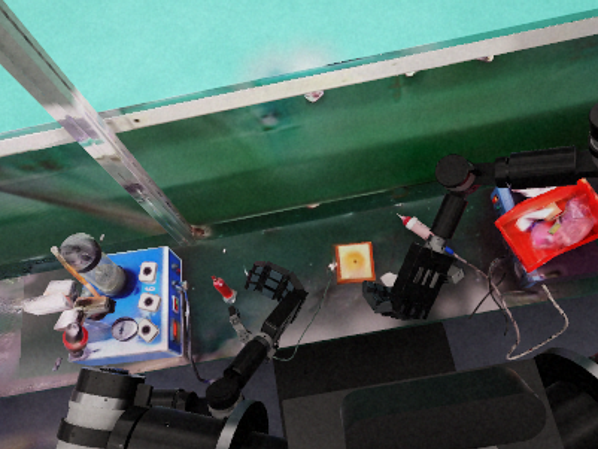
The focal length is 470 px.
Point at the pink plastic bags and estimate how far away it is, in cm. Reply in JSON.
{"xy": [571, 225], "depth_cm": 109.9}
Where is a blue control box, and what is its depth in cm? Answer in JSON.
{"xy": [109, 300], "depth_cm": 98.5}
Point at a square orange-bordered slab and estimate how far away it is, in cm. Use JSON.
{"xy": [355, 257], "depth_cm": 121.7}
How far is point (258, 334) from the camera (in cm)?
99.3
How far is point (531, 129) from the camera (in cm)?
131.1
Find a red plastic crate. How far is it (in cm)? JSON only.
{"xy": [521, 240], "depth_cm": 112.9}
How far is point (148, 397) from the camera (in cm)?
66.6
